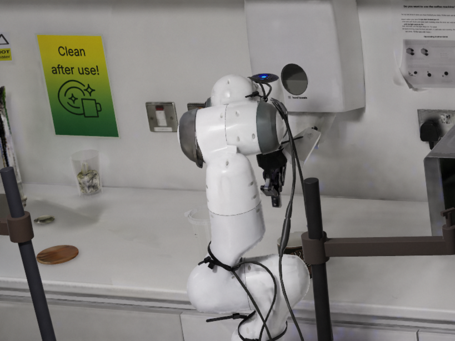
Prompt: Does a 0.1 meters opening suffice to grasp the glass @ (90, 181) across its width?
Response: yes

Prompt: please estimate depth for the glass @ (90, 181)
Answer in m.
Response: Relative to the camera, the glass @ (90, 181) sits at a depth of 5.0 meters.

